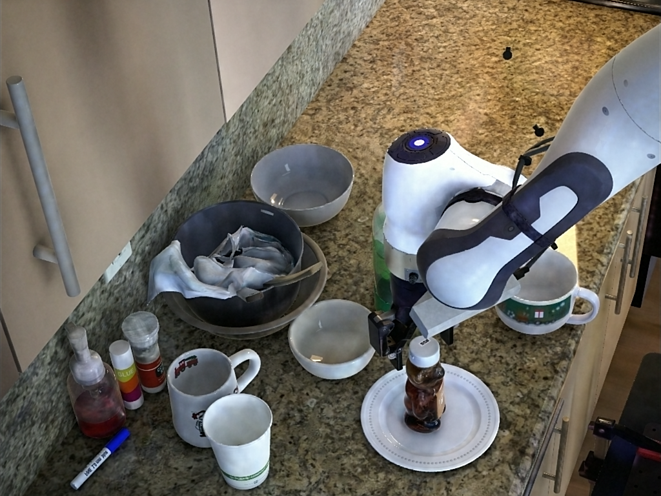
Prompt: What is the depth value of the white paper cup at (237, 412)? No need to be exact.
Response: 1.6 m, roughly.

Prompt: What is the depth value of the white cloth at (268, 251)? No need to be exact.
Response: 1.8 m, roughly.

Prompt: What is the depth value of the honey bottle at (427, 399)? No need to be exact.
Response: 1.6 m, roughly.

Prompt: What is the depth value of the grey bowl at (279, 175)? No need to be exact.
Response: 2.0 m, roughly.

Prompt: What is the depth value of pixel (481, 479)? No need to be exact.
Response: 1.5 m, roughly.

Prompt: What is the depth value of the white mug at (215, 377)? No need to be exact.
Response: 1.6 m, roughly.

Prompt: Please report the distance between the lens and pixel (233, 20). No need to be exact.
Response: Roughly 1.1 m from the viewpoint.

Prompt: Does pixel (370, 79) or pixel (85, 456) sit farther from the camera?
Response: Looks like pixel (370, 79).

